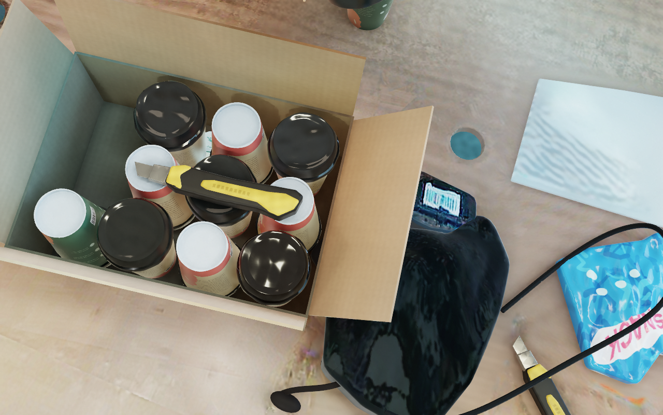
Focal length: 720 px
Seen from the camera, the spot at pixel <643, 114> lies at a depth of 40.2 inches.
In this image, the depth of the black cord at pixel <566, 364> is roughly 32.6 inches.
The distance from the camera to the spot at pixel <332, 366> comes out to 32.4 inches.
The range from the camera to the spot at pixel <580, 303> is 36.6 inches.
